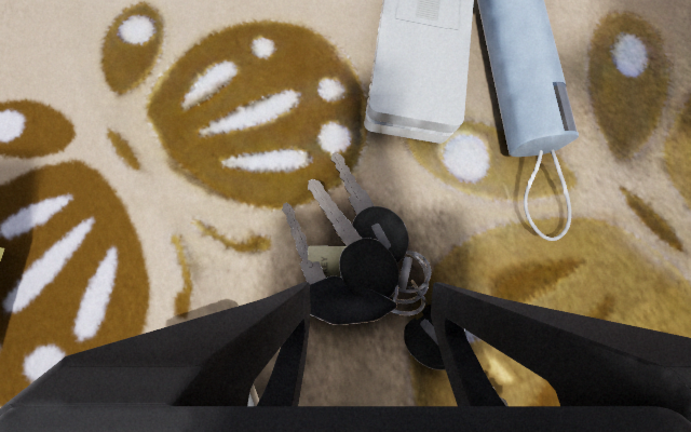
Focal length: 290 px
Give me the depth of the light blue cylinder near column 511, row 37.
15.3 cm
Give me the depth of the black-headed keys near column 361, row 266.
13.6 cm
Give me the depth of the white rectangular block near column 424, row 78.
14.8 cm
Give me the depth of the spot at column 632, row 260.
14.9 cm
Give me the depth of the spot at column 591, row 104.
17.0 cm
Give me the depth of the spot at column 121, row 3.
17.3 cm
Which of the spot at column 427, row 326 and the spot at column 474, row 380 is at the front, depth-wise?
The spot at column 474, row 380
